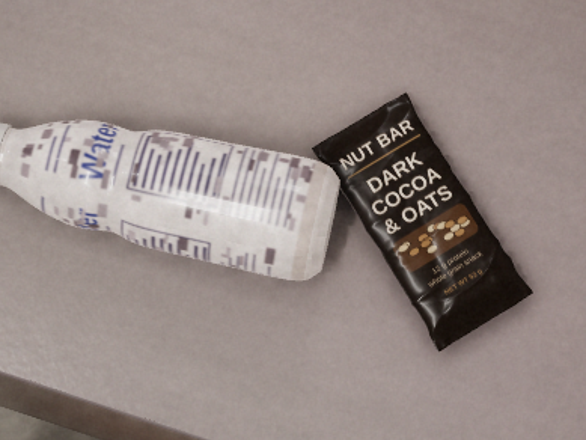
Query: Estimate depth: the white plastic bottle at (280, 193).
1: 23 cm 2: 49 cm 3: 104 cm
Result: 3
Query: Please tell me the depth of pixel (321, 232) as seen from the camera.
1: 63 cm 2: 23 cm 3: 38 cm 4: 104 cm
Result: 4
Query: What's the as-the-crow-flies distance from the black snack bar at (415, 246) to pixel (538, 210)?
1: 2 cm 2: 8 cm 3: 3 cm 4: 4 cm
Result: 2
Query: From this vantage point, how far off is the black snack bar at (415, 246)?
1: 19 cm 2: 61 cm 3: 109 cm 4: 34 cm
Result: 3
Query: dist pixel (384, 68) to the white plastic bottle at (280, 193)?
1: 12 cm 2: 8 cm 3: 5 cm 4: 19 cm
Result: 1
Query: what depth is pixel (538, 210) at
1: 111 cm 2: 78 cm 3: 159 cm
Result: 1
